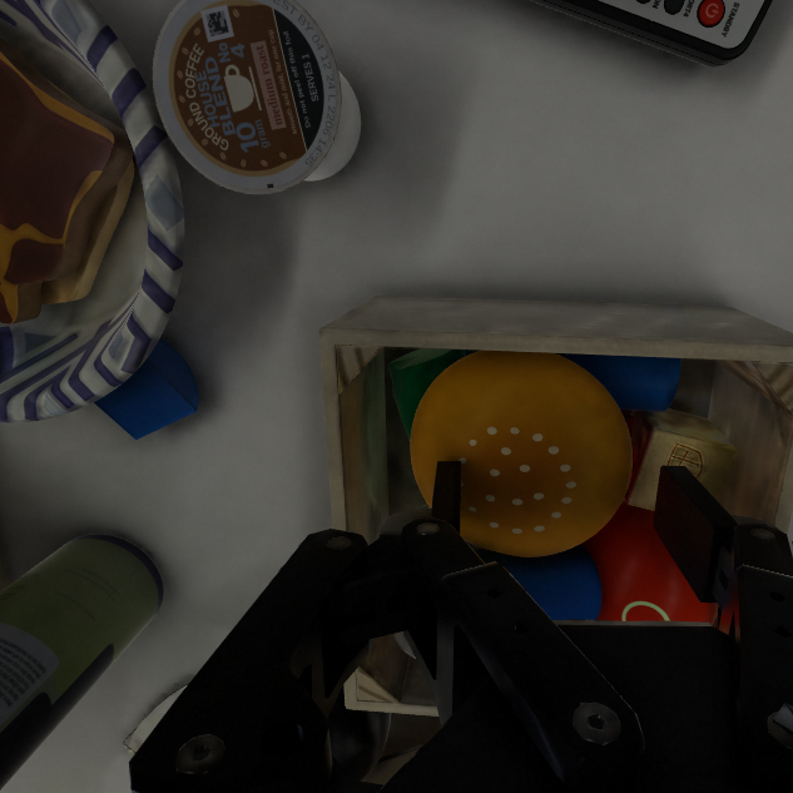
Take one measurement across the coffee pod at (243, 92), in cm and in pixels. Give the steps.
Real size ≈ 5.5 cm
Edges: (154, 92), (353, 92)
Size in the image = 353 − 154 = 199 px
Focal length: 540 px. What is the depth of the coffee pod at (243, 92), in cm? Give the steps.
Depth = focal length × real size / size in the image = 540 × 5.5 / 199 = 14.9 cm
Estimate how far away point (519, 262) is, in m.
0.20
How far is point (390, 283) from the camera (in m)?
0.20
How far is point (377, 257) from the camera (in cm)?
19.8
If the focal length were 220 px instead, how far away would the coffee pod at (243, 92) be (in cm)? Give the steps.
Depth = focal length × real size / size in the image = 220 × 5.5 / 199 = 6.1 cm
